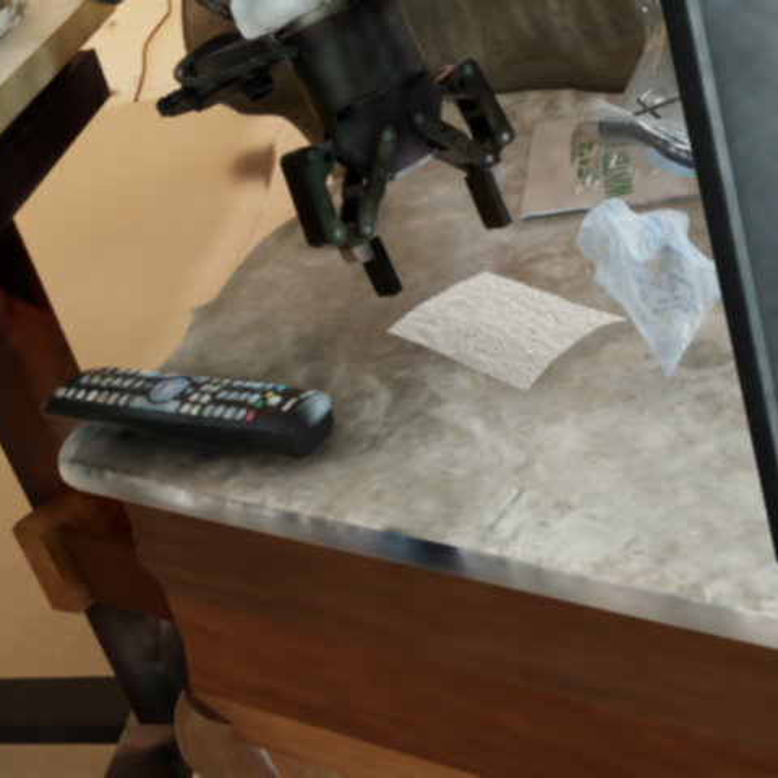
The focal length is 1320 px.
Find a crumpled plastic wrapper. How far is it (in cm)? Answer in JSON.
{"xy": [657, 256], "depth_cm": 76.7}
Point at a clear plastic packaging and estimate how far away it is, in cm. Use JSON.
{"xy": [608, 130], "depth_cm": 82.8}
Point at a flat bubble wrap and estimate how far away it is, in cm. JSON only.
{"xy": [511, 349], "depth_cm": 76.7}
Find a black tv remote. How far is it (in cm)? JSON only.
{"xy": [93, 397], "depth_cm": 82.7}
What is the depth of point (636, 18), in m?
1.00
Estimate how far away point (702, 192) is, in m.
0.38
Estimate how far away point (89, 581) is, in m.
1.05
